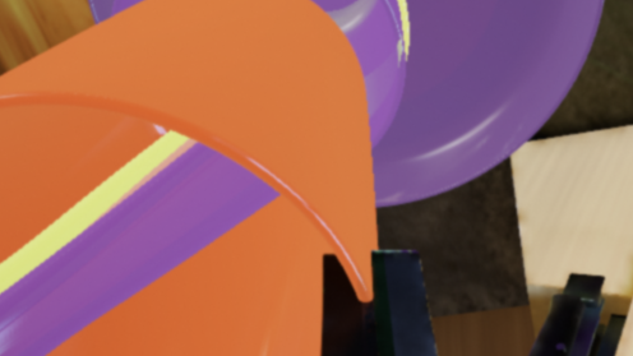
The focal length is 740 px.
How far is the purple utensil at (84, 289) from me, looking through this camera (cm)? Roughly 11.7cm from the viewpoint.
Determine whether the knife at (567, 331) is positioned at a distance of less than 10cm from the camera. Nope.
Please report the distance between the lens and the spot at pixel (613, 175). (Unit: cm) Approximately 32.6cm.
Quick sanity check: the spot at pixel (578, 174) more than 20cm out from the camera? Yep.
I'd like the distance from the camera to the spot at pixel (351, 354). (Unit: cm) Looks like 8.7cm.
